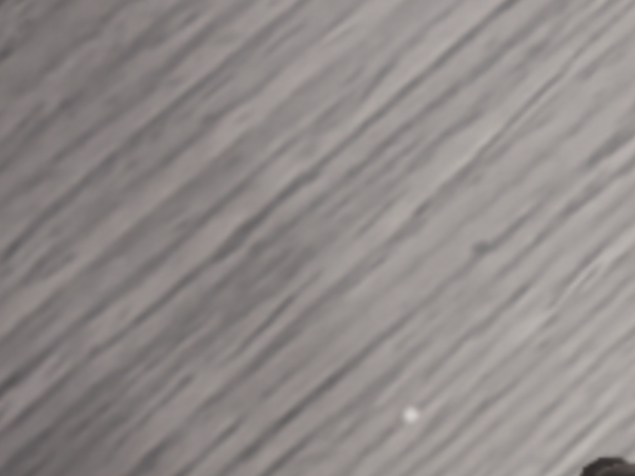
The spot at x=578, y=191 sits 0.157 m from the camera.
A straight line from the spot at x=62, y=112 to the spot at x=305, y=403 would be 0.038 m long.
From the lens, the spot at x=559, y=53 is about 0.157 m away.
